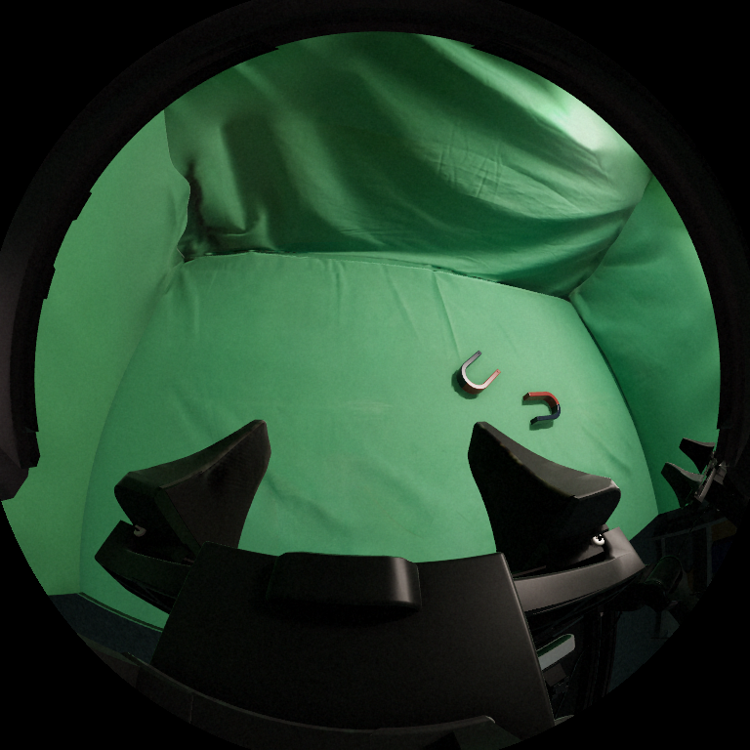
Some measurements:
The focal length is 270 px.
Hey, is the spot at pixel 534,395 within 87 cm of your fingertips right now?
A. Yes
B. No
A
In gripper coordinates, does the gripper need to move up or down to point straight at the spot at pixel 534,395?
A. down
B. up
A
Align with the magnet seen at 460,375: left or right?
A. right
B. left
A
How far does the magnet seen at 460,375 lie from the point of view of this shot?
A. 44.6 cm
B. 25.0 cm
A
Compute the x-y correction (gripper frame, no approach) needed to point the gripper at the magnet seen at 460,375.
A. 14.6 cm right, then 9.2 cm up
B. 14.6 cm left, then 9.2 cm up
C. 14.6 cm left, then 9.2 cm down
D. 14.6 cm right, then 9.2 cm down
D
